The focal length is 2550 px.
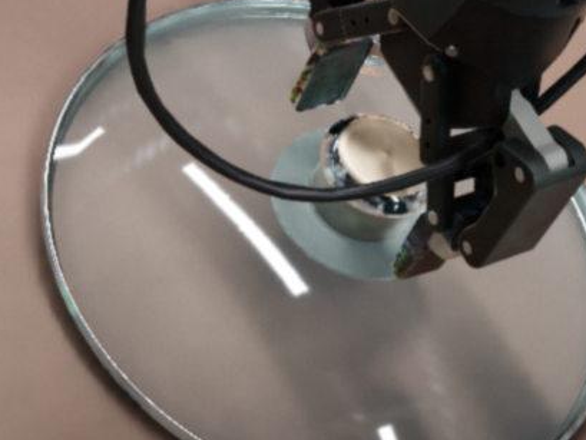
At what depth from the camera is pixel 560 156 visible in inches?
34.09

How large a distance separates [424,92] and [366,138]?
0.074 metres

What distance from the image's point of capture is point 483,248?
0.892 meters

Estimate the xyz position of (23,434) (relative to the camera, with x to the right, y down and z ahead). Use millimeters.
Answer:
(-97, 77, 917)

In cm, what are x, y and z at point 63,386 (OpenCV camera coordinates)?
(-8.4, 6.1, 93.4)

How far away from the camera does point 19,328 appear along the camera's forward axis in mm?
942

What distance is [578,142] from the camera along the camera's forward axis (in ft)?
2.861

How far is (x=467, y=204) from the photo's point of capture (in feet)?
2.996

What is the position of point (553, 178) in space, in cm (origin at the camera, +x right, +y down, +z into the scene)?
(8.8, -1.4, 86.2)

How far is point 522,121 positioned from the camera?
871mm

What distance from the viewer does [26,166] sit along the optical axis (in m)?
0.985

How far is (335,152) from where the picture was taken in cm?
95.4

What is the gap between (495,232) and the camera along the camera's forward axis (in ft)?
2.899
